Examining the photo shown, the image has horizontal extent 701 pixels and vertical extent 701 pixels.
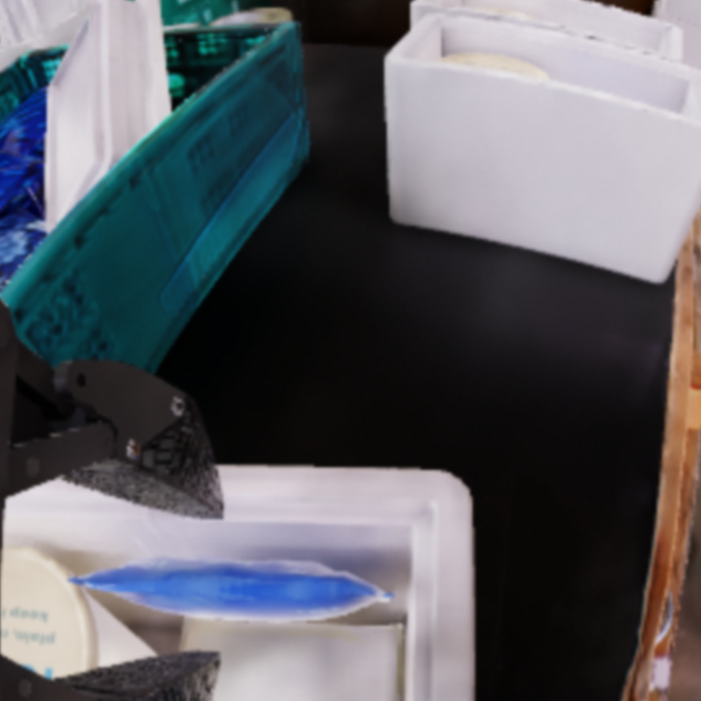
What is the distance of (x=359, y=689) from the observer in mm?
238

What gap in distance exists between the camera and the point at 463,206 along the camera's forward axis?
561 mm

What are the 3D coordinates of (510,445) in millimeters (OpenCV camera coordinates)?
(117, 67, 429)

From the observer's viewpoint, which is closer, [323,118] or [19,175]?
[19,175]

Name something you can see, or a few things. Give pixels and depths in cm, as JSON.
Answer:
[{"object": "white foam box", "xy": [603, 175], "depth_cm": 48.0}, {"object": "ice pack", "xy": [253, 582], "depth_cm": 18.9}]

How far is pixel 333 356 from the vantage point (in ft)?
1.625

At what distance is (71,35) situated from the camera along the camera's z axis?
0.799 meters

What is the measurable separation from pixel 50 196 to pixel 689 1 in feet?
4.288

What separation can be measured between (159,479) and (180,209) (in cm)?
38.4

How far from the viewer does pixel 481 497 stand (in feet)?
1.319

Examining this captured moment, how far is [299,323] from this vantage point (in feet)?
1.719

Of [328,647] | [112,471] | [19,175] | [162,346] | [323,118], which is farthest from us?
[323,118]

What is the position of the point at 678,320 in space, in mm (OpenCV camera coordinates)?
(302, -45, 515)

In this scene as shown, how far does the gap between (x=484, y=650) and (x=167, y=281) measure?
1.224 feet

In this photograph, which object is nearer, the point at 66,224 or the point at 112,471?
the point at 112,471

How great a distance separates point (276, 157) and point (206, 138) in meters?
0.139

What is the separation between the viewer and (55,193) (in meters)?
0.555

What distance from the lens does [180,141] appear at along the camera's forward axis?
45.8cm
